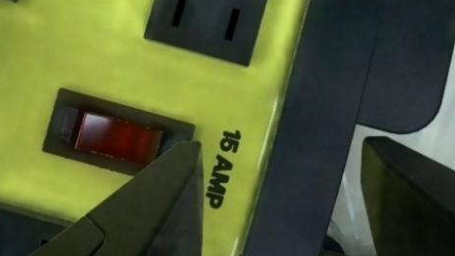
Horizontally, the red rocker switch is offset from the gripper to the left.
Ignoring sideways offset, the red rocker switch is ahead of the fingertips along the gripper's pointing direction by two centimetres.
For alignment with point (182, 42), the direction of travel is left.
